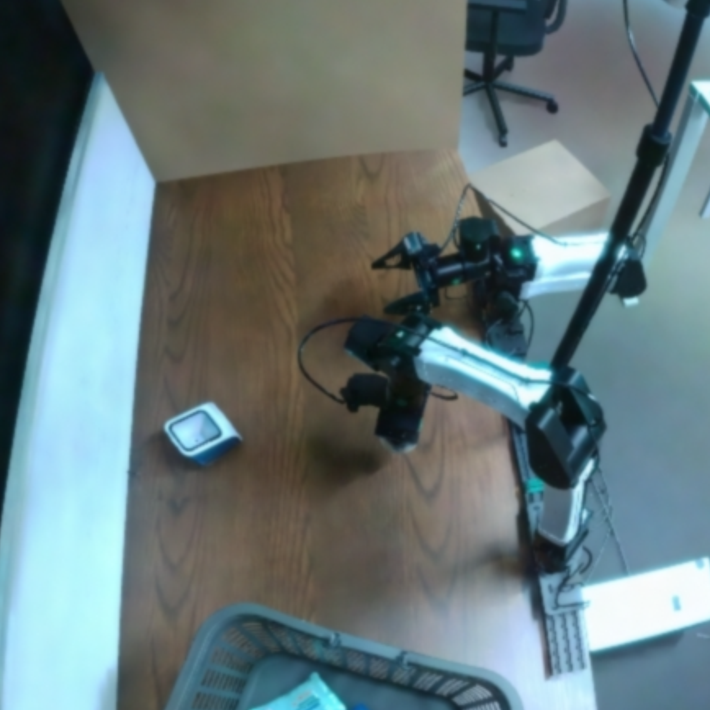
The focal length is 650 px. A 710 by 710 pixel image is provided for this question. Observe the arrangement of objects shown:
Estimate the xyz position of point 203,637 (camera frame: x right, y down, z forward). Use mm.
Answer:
(-187, 371, 778)

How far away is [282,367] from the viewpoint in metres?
1.309

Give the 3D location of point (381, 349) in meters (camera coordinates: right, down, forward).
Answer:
(0.036, -0.008, 0.866)

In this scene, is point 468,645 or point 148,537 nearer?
point 468,645

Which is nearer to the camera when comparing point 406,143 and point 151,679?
point 151,679

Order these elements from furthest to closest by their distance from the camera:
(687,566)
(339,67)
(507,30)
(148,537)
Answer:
(507,30)
(687,566)
(339,67)
(148,537)

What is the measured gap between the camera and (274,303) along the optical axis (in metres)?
1.392

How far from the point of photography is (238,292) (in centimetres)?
141.3

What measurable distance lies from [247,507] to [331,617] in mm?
255

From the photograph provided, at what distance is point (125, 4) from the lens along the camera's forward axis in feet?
3.716

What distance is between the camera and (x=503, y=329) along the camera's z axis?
1.286 meters

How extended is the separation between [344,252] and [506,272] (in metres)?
0.446

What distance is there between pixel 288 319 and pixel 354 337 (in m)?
0.451

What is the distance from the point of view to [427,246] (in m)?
1.085

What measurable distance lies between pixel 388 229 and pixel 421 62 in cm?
39.4

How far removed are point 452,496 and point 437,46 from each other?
37.22 inches

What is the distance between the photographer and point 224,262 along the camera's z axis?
145.9cm

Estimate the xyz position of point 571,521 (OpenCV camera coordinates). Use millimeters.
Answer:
(311, 233, 872)

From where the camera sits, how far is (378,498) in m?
1.159

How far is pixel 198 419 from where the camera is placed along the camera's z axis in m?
1.194

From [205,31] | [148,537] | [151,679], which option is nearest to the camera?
[151,679]

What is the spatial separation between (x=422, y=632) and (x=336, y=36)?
1.187 metres

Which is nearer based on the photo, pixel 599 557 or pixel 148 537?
pixel 148 537
